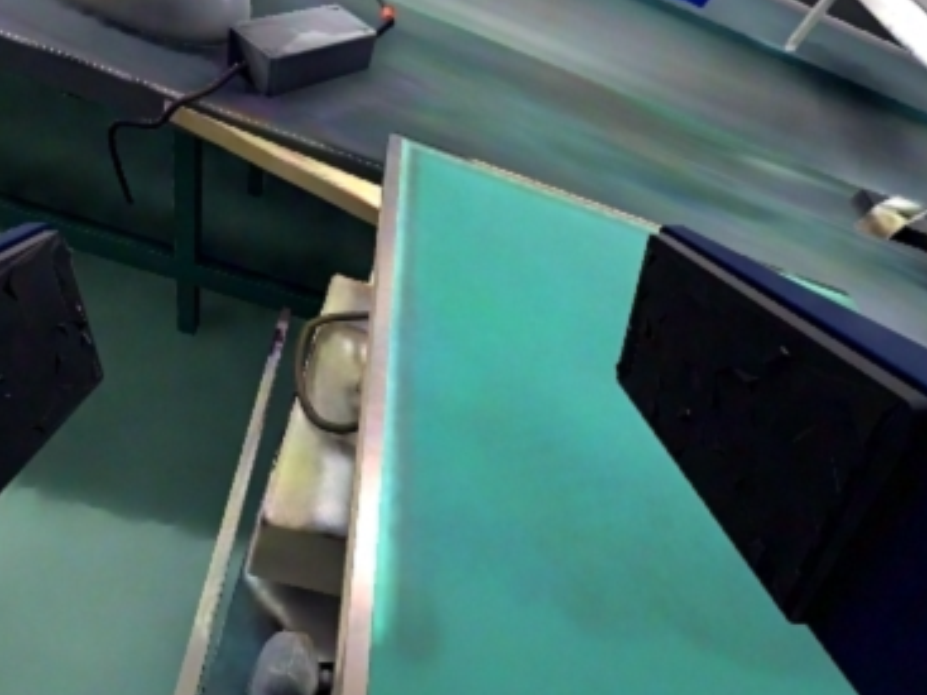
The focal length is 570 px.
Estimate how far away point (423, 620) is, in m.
0.253
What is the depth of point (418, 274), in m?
0.382
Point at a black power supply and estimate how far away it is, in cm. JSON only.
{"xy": [324, 56], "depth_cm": 55.0}
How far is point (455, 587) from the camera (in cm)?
26.6
